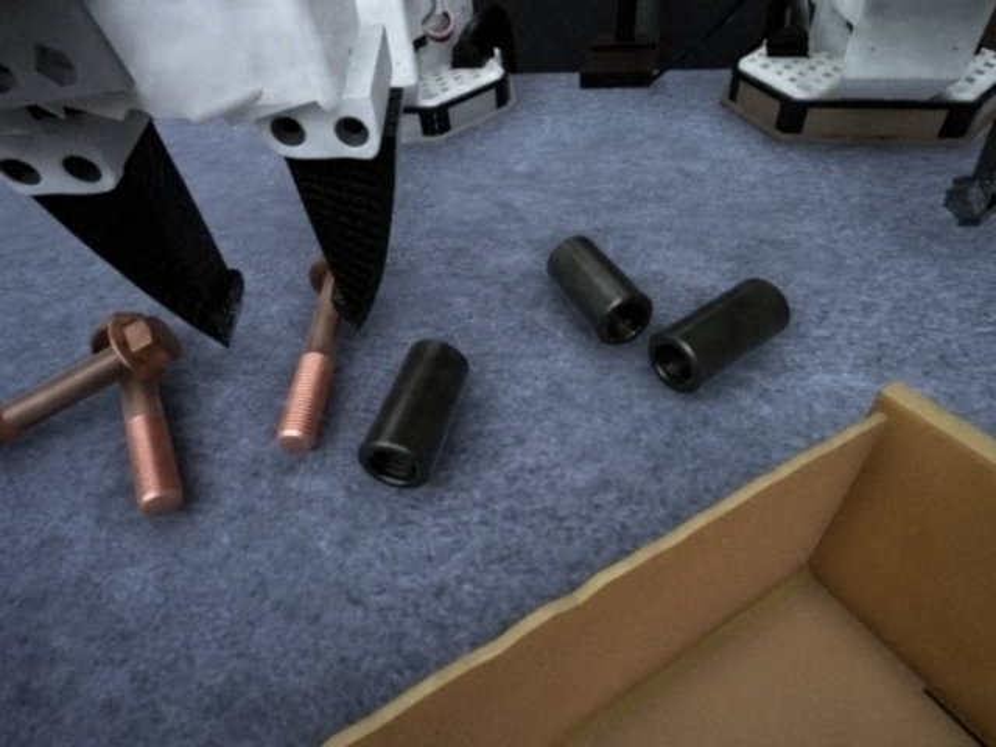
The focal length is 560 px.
The dark sleeve @ (406, 444), length end to end in centimetres? Just the number.
3.9

Looking at the picture, what's the actual width of the dark sleeve @ (406, 444) in centimetres? Just the number.
1.7

